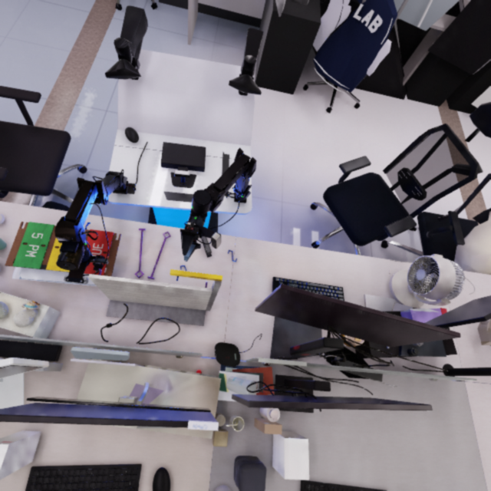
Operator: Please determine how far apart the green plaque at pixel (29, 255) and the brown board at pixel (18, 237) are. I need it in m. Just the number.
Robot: 0.10
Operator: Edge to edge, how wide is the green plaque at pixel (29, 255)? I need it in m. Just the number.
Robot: 0.10
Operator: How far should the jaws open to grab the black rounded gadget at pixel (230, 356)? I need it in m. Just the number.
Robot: 0.11
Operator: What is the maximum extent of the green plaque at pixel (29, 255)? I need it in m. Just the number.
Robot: 0.19
